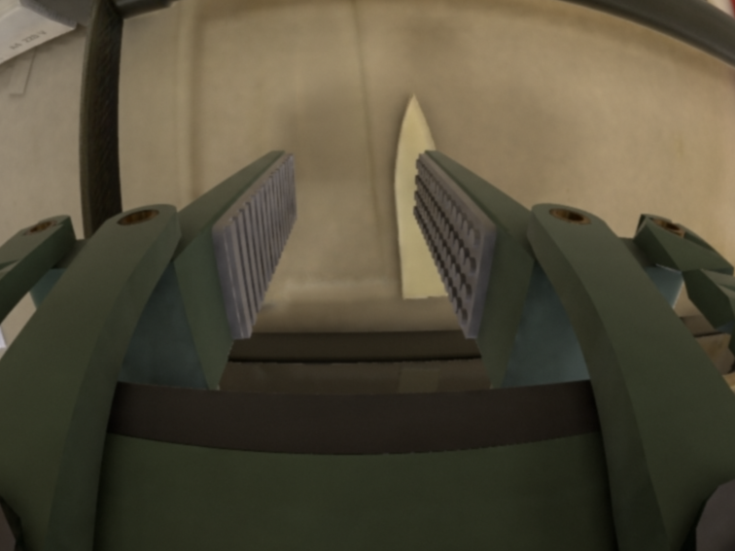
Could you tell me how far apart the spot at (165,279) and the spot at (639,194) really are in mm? 232
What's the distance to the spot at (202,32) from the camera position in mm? 153
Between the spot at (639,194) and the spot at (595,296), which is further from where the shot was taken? spot at (639,194)
